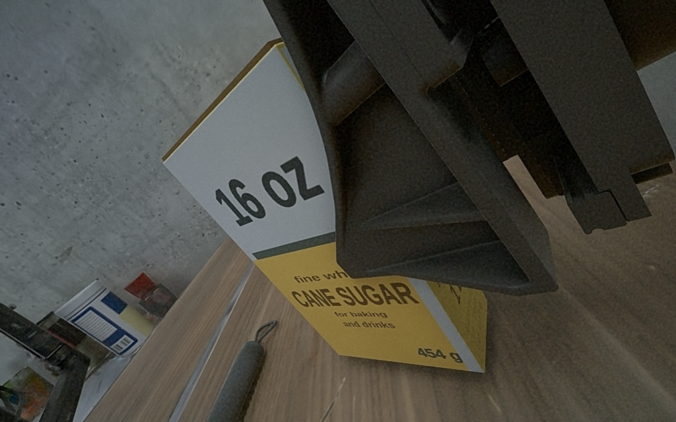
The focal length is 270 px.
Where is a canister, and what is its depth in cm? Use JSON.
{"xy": [125, 326], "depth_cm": 75.9}
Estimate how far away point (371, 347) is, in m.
0.166
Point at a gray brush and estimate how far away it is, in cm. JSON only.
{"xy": [239, 369], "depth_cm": 24.5}
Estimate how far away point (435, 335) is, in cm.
13.1
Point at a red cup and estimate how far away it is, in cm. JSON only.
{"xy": [138, 287], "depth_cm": 86.2}
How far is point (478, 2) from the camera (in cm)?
6.5
